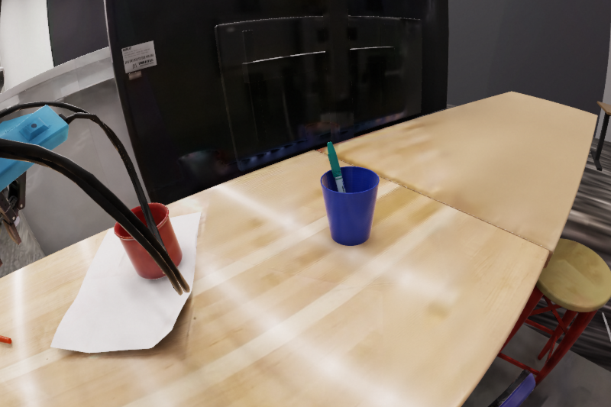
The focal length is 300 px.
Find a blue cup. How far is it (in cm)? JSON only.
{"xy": [355, 205], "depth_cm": 38.5}
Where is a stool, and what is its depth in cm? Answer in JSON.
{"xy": [572, 285], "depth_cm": 64.8}
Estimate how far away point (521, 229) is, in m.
0.431
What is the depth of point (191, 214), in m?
0.506
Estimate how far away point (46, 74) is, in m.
0.840
